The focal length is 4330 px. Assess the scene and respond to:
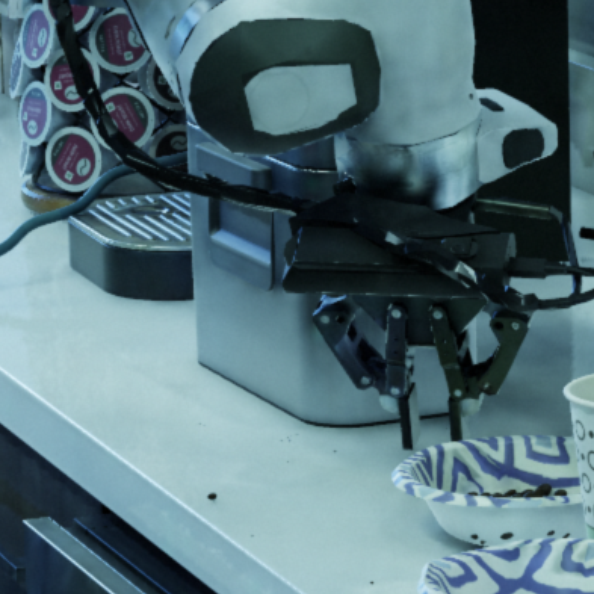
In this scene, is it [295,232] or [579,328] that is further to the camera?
[579,328]

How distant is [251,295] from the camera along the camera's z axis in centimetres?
280.8

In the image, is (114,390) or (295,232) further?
(114,390)

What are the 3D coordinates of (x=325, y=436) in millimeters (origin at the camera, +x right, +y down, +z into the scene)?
(18, 87, 2721)

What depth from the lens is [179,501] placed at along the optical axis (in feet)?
8.467

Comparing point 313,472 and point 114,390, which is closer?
point 313,472

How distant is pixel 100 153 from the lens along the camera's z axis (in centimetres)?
337.7

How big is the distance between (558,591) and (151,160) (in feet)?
1.449

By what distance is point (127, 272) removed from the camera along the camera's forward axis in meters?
3.120

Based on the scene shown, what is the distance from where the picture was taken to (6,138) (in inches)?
148.51

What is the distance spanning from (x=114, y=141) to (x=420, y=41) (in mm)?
231

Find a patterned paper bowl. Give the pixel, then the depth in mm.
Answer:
[490,581], 2311 mm

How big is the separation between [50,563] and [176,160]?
0.654 m

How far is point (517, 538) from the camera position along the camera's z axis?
244.3 cm

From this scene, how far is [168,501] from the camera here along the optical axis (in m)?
2.597

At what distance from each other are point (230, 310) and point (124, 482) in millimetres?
209

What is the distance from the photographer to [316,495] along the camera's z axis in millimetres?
2584

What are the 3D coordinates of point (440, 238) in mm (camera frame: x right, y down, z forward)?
(83, -34, 2507)
